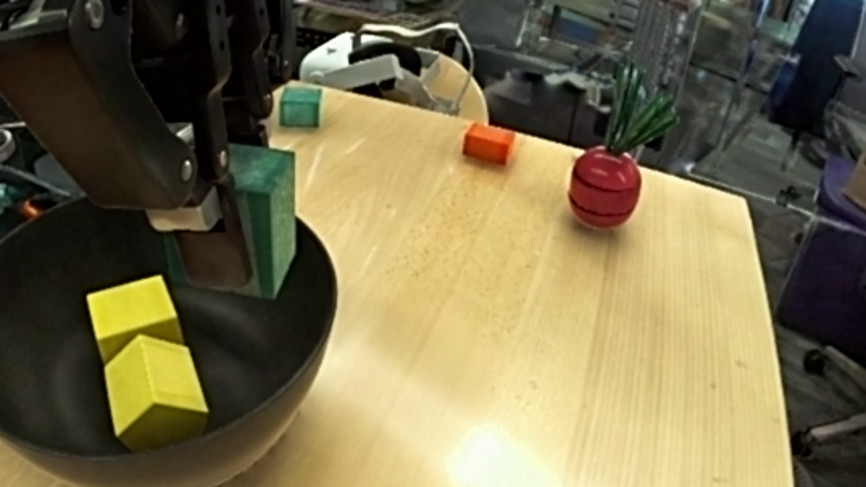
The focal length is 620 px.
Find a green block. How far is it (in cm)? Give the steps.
Position in the image: (270, 170)
Edges: (254, 296), (266, 146)
Size in pixels = √((266 − 254)² + (296 − 146)²) = 150 px
True size ≈ 4.7 cm
Depth = focal length × true size / size in pixels = 620 × 4.7 / 150 = 19.4 cm
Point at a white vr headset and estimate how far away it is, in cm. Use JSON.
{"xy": [365, 55], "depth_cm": 78.3}
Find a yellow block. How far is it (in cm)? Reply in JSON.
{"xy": [171, 415], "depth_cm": 22.2}
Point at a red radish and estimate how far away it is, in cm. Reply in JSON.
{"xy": [594, 174], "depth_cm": 40.1}
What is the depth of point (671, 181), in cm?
51.4
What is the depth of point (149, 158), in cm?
11.9
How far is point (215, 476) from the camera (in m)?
0.20
